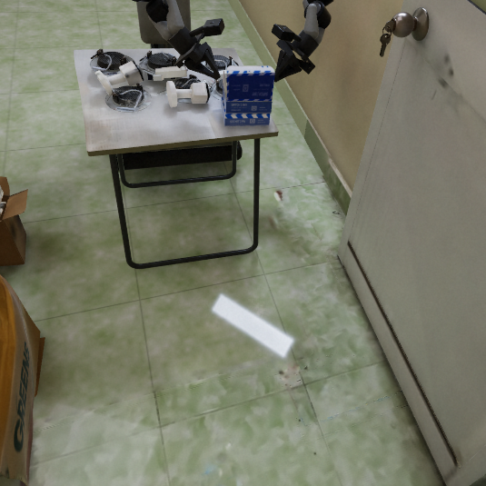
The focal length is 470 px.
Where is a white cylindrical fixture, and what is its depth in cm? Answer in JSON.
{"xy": [127, 70], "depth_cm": 123.0}
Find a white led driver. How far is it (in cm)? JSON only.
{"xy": [163, 73], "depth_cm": 128.1}
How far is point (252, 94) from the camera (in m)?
1.186
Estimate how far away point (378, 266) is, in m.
1.376
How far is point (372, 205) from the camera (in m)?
1.348
